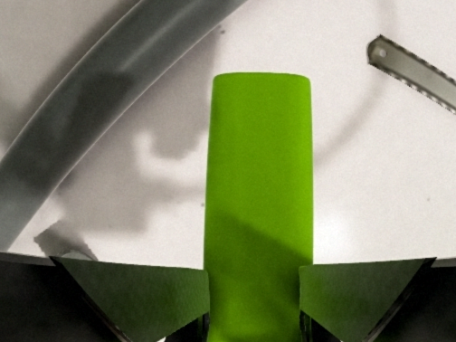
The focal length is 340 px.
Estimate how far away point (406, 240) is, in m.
0.19
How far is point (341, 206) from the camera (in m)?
0.18
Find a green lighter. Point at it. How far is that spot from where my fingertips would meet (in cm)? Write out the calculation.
Where the fingertips would meet: pixel (257, 304), depth: about 7.5 cm
Green lighter: pixel (248, 321), depth: about 6.5 cm
Ahead = object depth - fingertip depth = 6.5 - 7.5 = -1.0 cm
Right of the fingertips: about -0.2 cm
Down from the fingertips: about 0.0 cm
Straight-line distance = sqrt(ahead^2 + right^2 + down^2) = sqrt((-1.0)^2 + (-0.2)^2 + 0.0^2) = 1.0 cm
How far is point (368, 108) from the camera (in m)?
0.17
